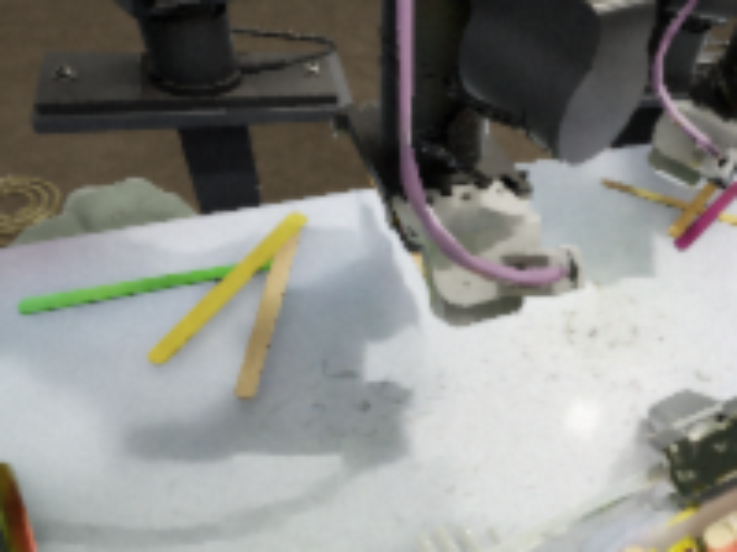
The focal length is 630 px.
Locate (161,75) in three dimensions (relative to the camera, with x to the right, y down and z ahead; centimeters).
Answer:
(-13.9, -15.5, 57.1)

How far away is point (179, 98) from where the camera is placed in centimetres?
57.2

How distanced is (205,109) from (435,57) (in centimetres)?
32.5

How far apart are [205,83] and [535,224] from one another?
0.357m

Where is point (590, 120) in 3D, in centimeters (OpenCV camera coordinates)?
(9.2, -6.4, 24.2)

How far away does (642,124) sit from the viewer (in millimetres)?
664

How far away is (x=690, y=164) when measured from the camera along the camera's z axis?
0.383 metres

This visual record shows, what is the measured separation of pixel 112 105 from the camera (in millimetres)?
568

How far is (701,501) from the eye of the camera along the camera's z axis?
0.248 m

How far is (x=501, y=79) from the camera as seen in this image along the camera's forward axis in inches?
9.77

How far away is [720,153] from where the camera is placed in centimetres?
35.2

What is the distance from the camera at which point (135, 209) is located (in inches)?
36.18

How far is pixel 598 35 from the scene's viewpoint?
8.29 inches

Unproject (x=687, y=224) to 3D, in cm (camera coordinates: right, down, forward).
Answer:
(26.6, -4.4, 47.0)
